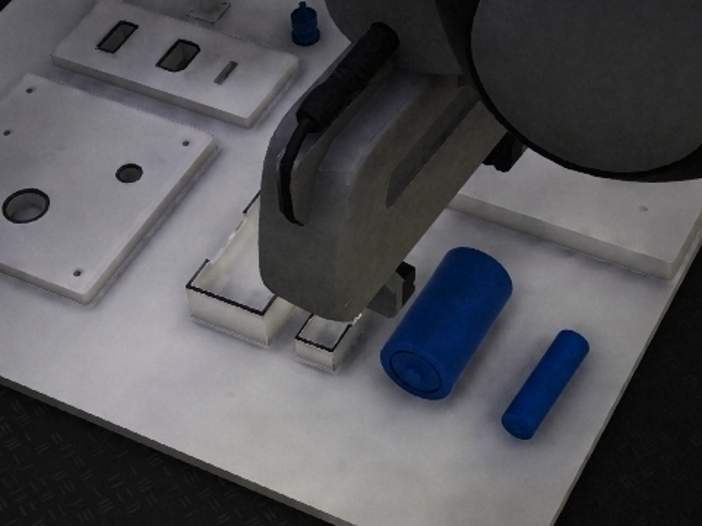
Estimate how far from the lens the thin blue cylinder seen at x=546, y=387 is. (in cm) No need to be exact.
66 centimetres

What's the depth of the large blue cylinder seen at x=454, y=314 in this frame (cm)? No need to be exact.
66 centimetres

i need the depth for point x=601, y=116
(in cm) No need to be exact.
39 centimetres

What depth does the camera see point x=399, y=135 at (cm)? No need to be exact.
53 centimetres

Tell me how much more distant point x=376, y=224 is than point x=525, y=105. (in cm) No need to be exact.
14 centimetres

What depth would a depth sensor at the camera report for point x=13, y=333 (cm)? No need to be exact.
71 centimetres

Give me the depth of point x=679, y=57. (in cm) No need to be exact.
38 centimetres

please estimate depth for point x=512, y=94
(in cm) No need to be exact.
40 centimetres

